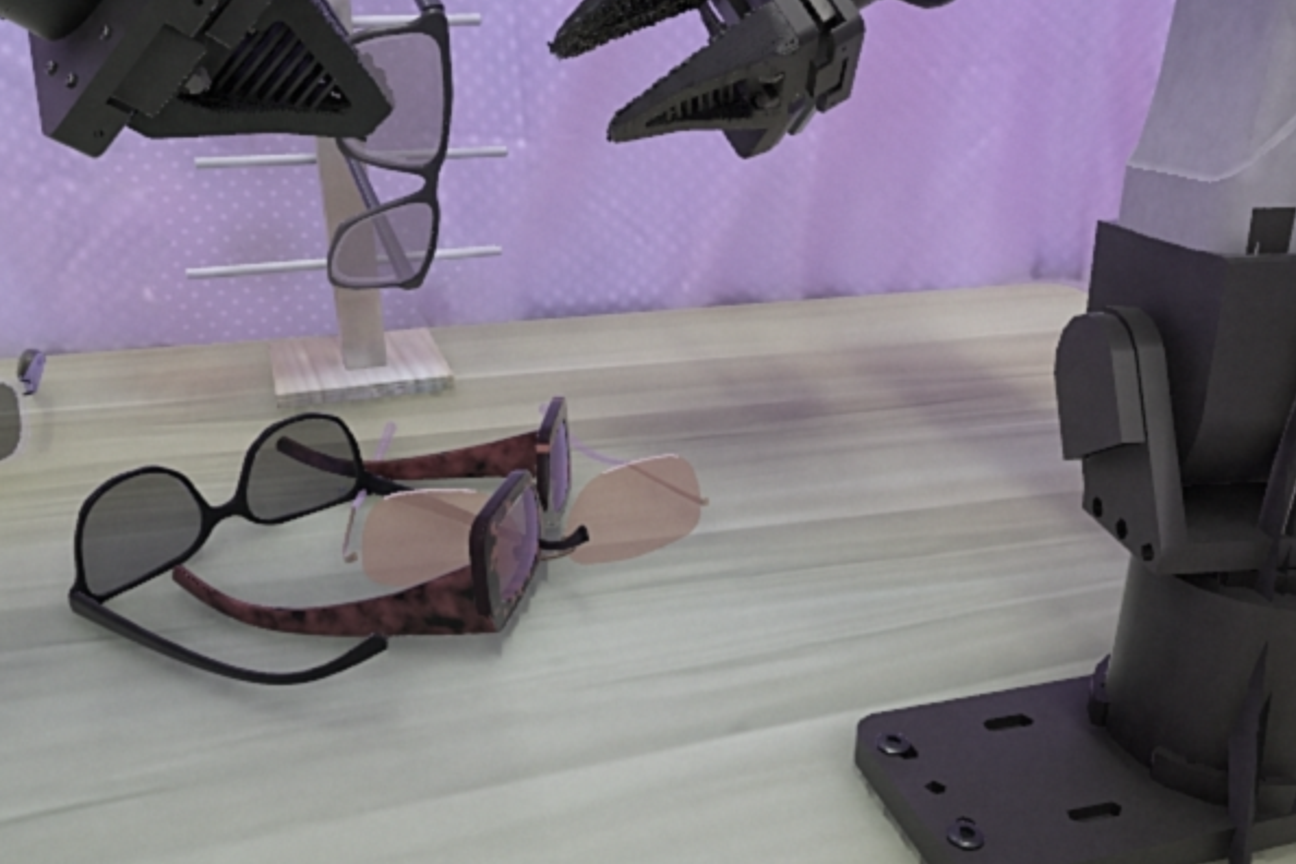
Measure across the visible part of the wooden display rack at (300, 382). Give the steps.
Real size ≈ 9.4 cm
Opposite edges: (270, 351), (429, 333)
Size in the image = √((429 − 270)² + (351 − 333)²) = 160 px
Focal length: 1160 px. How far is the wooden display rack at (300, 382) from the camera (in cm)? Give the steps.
Depth = focal length × real size ÷ size in the image = 1160 × 9.4 ÷ 160 = 68.2 cm
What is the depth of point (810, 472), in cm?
53.5
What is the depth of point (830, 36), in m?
0.441
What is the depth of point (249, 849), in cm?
31.2
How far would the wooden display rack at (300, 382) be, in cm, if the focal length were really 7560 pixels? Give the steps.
Depth = focal length × real size ÷ size in the image = 7560 × 9.4 ÷ 160 = 444.1 cm
